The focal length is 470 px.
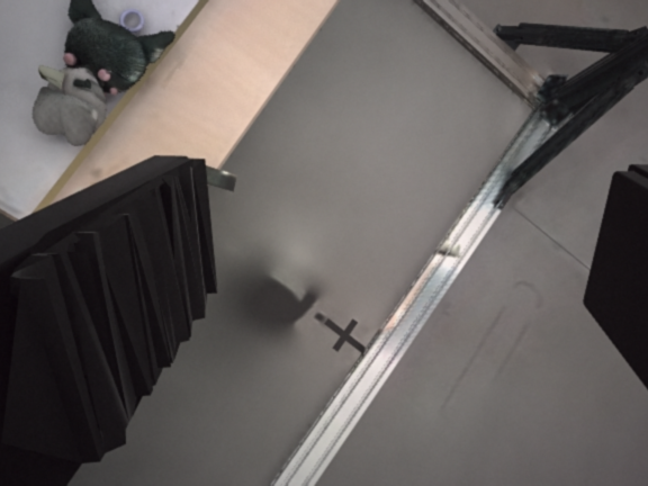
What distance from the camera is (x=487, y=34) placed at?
1275 mm

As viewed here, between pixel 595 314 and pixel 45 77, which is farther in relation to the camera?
pixel 45 77

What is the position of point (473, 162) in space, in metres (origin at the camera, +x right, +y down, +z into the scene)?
(0.407, -0.219, 1.249)

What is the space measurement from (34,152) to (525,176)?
3.598 feet

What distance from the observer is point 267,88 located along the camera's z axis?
538 mm

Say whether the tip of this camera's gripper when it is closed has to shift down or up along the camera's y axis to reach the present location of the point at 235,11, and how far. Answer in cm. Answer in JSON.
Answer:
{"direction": "up", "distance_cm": 26.4}

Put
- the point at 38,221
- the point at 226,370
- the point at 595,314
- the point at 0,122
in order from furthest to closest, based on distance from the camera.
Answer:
the point at 226,370 → the point at 0,122 → the point at 595,314 → the point at 38,221

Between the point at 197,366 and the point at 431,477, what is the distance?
2.069 feet

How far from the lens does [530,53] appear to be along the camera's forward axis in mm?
1319

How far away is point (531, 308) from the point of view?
1234mm

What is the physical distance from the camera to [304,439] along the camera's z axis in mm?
1084

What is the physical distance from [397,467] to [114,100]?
102.0cm

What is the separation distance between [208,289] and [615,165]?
5.053ft

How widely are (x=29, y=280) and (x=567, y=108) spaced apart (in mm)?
1415

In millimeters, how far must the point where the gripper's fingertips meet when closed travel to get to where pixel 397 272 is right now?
1106

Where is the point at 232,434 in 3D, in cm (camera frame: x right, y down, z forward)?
(-20.6, 43.5, 106.8)

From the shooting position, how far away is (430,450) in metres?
1.144

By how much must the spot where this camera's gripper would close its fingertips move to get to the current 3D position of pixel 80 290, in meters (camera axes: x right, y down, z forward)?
(-0.042, 0.007, -0.034)

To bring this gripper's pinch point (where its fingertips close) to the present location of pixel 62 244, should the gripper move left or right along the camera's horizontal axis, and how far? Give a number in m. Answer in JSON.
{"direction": "left", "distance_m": 0.043}

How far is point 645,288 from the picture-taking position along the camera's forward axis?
0.068 m

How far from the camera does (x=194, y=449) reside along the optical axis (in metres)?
1.051

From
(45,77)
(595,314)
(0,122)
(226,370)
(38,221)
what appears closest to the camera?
(38,221)

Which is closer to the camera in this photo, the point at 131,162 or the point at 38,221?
the point at 38,221

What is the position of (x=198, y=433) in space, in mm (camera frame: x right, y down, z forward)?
(-278, 426, 1056)

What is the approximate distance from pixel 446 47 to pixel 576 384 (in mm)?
988

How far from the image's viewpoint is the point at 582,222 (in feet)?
4.236

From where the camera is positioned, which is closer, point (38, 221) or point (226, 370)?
point (38, 221)
